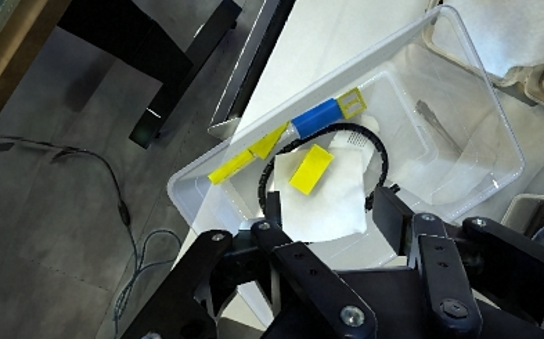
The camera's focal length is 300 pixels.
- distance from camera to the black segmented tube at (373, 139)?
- 38.4cm
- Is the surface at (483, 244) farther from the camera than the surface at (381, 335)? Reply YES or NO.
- YES
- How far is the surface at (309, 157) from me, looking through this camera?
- 37.1cm
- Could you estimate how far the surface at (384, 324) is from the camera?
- 7.3cm
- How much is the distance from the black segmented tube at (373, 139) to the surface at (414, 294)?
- 32.4cm
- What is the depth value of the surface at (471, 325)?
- 6.4cm
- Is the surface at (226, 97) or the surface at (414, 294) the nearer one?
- the surface at (414, 294)
